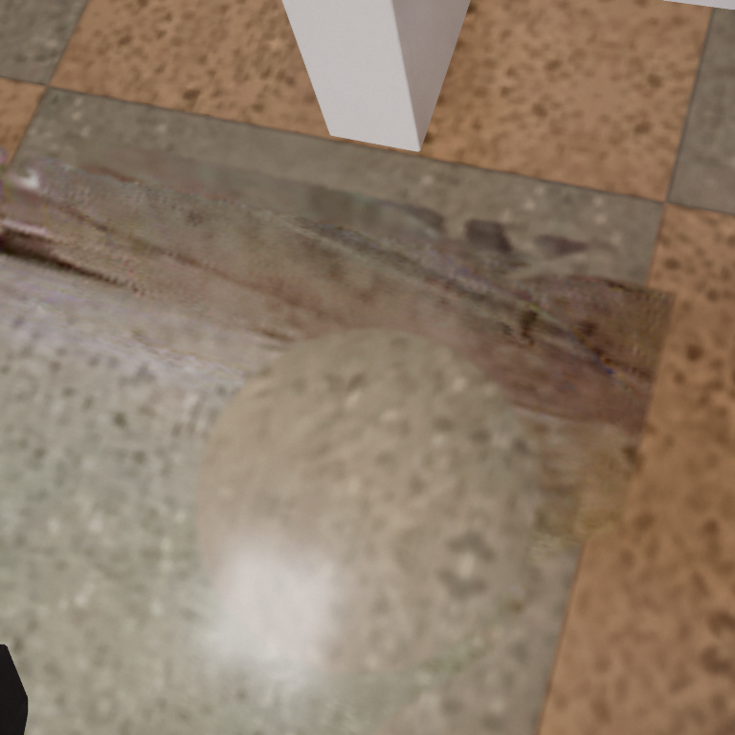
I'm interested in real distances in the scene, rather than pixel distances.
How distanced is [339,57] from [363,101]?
6.9 cm

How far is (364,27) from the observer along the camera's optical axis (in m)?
0.79

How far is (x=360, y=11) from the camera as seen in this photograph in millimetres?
774

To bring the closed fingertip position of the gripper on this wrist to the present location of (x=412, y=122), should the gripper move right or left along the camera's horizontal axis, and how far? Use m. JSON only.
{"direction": "right", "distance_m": 0.043}

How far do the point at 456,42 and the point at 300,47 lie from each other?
23.5 centimetres

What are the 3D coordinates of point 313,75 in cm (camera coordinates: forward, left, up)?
(89.2, 5.5, 30.0)

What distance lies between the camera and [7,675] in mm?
110

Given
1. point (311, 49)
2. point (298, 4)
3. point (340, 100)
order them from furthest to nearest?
point (340, 100), point (311, 49), point (298, 4)

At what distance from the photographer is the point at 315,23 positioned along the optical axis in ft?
2.66

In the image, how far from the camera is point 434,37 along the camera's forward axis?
91.0cm

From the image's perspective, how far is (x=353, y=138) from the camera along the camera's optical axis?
98.7 centimetres

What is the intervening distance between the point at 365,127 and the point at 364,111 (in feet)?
0.10

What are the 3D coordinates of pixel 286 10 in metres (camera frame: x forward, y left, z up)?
(0.805, 0.075, 0.330)

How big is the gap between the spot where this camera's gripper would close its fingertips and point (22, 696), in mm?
50

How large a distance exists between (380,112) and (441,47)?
10.9 centimetres

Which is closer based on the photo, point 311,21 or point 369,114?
point 311,21

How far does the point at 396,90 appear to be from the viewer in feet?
2.86

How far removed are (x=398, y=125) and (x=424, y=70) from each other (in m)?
0.06

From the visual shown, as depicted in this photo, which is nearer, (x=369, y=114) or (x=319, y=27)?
(x=319, y=27)

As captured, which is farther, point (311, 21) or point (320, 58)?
point (320, 58)

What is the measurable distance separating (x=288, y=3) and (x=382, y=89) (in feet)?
0.43

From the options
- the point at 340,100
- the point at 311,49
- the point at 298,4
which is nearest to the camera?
the point at 298,4

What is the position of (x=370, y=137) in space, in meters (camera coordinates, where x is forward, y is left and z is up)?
(0.973, -0.004, 0.257)

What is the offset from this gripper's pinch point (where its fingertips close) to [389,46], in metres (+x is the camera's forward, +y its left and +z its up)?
(0.695, -0.016, 0.338)

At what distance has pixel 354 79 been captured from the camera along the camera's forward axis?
2.878 ft

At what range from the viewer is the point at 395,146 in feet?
3.20
